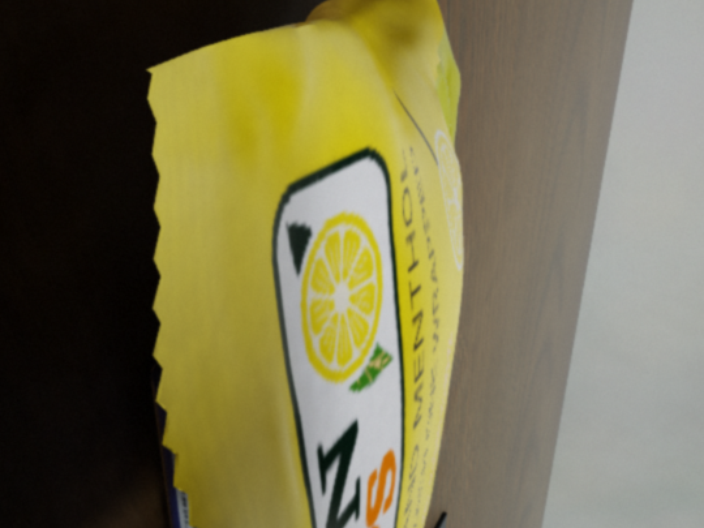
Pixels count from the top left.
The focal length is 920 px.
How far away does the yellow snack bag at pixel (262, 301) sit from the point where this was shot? approx. 0.064 m
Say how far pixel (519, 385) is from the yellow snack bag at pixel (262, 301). approx. 0.520 m
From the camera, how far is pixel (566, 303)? approx. 0.646 m
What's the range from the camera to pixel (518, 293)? approx. 0.476 m
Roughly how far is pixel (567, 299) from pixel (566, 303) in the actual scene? approx. 0.003 m
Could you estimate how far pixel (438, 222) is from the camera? approx. 0.099 m
